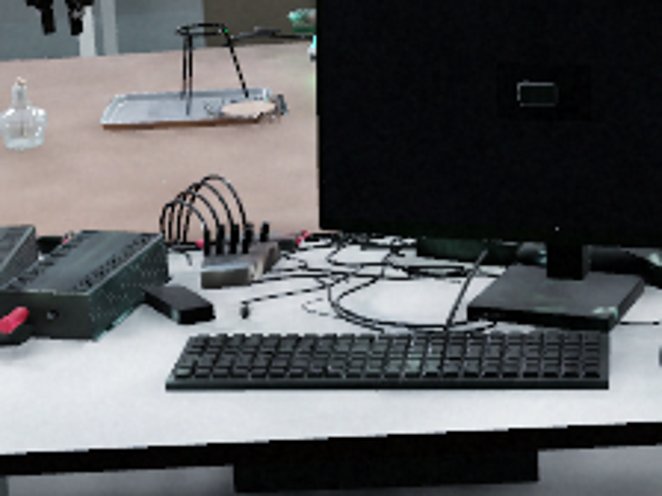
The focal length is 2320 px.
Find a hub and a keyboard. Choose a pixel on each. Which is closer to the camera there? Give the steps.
Hub: pixel (226, 261), depth: about 279.5 cm
Keyboard: pixel (512, 370), depth: about 236.1 cm
Depths: 236.1 < 279.5
Closer: keyboard
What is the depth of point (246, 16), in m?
4.87
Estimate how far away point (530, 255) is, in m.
2.71
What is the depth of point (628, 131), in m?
2.48
